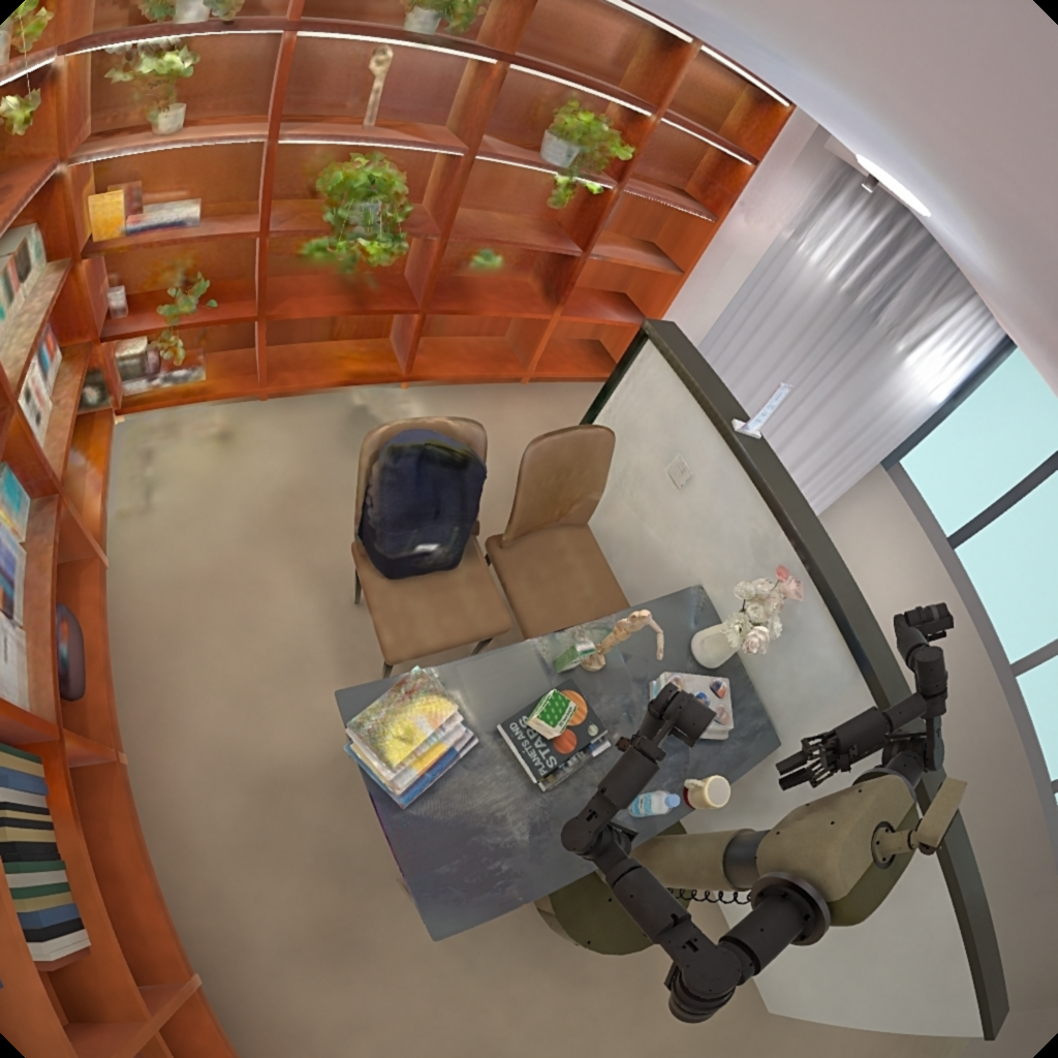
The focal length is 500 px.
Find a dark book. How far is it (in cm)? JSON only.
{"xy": [553, 752], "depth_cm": 109.4}
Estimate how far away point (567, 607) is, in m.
1.74
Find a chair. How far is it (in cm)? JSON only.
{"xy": [557, 565], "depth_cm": 181.6}
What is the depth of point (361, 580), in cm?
154.7
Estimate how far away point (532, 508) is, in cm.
171.6
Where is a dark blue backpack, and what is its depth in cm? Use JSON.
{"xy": [413, 529], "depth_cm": 142.0}
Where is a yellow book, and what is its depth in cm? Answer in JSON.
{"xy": [408, 718], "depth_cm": 96.6}
